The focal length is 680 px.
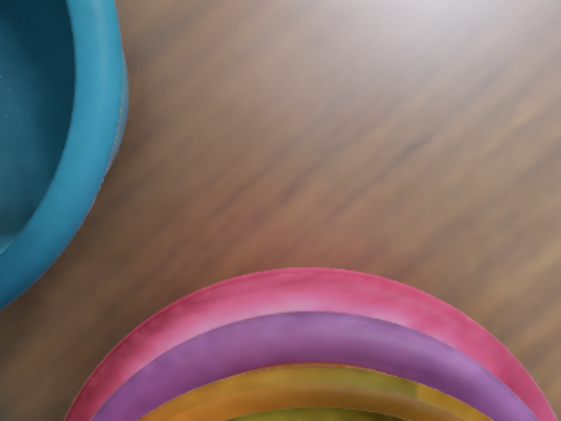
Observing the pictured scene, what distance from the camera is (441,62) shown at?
127 mm

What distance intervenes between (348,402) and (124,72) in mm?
80

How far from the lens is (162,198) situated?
0.428 feet

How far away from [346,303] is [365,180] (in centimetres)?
4.9

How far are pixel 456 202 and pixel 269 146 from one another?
3.7cm

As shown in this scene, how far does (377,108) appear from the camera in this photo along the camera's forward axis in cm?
12.8

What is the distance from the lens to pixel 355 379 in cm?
6.4

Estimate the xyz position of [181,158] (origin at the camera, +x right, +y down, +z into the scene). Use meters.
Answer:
(-0.019, -0.010, 0.129)

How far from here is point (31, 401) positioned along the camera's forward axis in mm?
135

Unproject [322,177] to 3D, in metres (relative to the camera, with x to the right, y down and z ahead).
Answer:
(0.008, -0.006, 0.130)

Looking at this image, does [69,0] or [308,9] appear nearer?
[69,0]

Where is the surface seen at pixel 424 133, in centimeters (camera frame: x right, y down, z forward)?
(2.7, -1.4, 12.8)

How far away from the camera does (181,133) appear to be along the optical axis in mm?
129

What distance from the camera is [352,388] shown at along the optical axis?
6.4 centimetres

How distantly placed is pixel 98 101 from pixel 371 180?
0.062 meters

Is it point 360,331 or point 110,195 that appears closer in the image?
point 360,331

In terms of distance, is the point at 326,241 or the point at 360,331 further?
the point at 326,241

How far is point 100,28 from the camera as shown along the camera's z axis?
0.269ft

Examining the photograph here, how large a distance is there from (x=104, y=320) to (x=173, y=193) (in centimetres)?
2.9

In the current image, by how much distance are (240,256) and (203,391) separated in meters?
0.067

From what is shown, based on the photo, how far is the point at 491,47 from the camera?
127 millimetres
